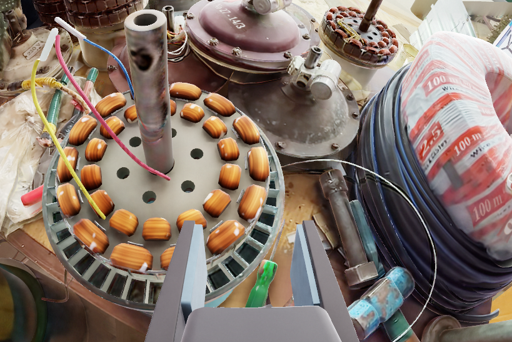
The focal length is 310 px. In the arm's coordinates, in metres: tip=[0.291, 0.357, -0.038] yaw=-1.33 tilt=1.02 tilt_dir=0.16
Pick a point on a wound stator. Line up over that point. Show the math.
Wound stator: at (359, 32)
Where the gripper would land: (233, 273)
Offset right in the picture: about 0.183 m
Offset up in the picture: about 0.348 m
Picture right, in the arm's axes = (cos(yaw), sin(yaw)) = (cos(-1.33), sin(-1.33)) = (0.238, -0.971)
Picture up, in the arm's axes = (-sin(yaw), cos(yaw)) = (0.971, 0.238)
Move = offset right * picture right + offset up * picture up = 0.183 * (0.238, -0.971) + 0.348 * (0.971, 0.238) = (0.381, -0.095) m
New position = tip + move = (0.291, 0.357) + (0.381, -0.095) = (0.672, 0.262) m
Distance to move = sqrt(0.381^2 + (-0.095)^2) = 0.393 m
Lined up already (within 0.02 m)? 0.393 >= 0.02, so no
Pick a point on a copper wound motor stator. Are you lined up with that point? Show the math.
Copper wound motor stator: at (177, 138)
Where the gripper would land: (233, 273)
Offset right in the picture: about -0.036 m
Offset up in the picture: about 0.070 m
Picture right, in the arm's axes = (cos(yaw), sin(yaw)) = (cos(-1.33), sin(-1.33)) = (0.238, -0.971)
Picture up, in the arm's axes = (-sin(yaw), cos(yaw)) = (0.971, 0.238)
Move = offset right * picture right + offset up * picture up = -0.036 * (0.238, -0.971) + 0.070 * (0.971, 0.238) = (0.059, 0.052) m
New position = tip + move = (0.291, 0.357) + (0.059, 0.052) = (0.350, 0.409) m
Distance to move = sqrt(0.059^2 + 0.052^2) = 0.079 m
Lined up (within 0.02 m)? 0.079 >= 0.02, so no
